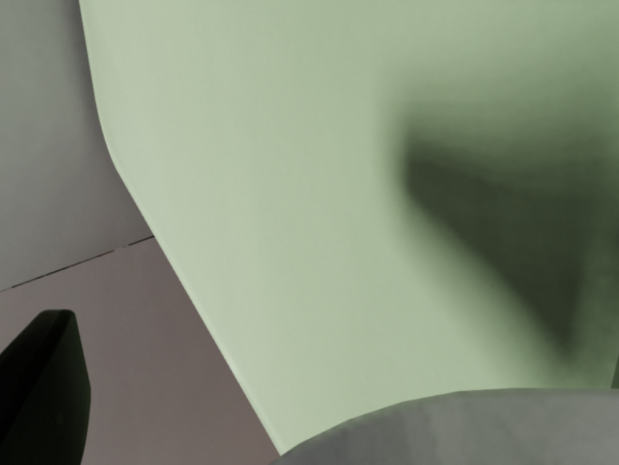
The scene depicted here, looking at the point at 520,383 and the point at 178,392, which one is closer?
the point at 520,383

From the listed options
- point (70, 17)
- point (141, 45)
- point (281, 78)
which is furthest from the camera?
point (70, 17)

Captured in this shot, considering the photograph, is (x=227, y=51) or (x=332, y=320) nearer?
(x=332, y=320)

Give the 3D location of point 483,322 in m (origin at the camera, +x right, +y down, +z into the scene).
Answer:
(0.029, 0.015, 0.146)

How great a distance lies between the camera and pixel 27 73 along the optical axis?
44.9 centimetres

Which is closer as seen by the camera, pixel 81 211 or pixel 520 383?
pixel 520 383

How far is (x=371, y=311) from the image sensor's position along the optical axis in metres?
0.19

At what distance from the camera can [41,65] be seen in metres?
0.45

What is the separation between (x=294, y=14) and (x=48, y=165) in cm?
31.9

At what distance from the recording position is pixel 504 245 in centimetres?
13.4

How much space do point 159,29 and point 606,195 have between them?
8.44 inches

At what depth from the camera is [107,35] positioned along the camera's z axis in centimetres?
38.0

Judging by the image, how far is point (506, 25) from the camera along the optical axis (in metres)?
0.12

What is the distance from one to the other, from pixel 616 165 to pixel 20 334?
0.09 meters

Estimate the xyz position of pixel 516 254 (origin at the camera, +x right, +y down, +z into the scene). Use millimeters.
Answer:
(31, 3, 132)

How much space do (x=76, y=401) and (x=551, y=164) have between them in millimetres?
82

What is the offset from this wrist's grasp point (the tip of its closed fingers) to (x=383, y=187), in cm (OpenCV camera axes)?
(0.4, -2.6, 2.0)

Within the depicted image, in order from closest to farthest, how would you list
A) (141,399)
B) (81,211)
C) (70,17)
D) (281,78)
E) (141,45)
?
(281,78) < (141,45) < (70,17) < (81,211) < (141,399)

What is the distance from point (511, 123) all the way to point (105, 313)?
17.89 inches

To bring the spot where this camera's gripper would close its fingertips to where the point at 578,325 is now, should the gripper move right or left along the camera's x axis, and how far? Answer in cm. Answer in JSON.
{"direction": "right", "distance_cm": 2.7}

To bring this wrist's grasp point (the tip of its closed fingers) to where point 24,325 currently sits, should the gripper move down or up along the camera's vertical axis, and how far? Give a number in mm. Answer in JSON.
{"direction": "down", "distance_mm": 36}

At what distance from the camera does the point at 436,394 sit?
16.9 centimetres

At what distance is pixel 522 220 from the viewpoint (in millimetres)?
128

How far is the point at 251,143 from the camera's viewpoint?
23.5 cm

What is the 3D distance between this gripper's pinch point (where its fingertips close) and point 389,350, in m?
0.04

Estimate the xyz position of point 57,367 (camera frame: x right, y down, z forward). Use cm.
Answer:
(-3.8, 2.0, 13.2)

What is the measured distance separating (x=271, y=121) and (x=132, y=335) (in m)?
0.38
